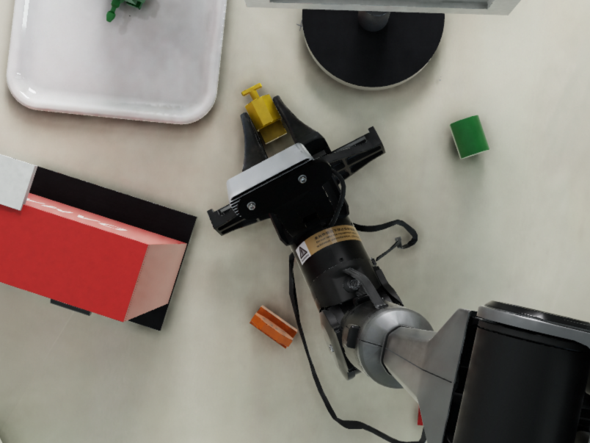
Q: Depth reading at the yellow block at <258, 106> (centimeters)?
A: 79.5 centimeters
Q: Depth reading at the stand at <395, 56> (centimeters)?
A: 79.9 centimeters
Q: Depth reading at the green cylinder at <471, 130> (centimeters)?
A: 78.9 centimeters
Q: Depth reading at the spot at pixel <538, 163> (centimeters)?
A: 81.3 centimeters
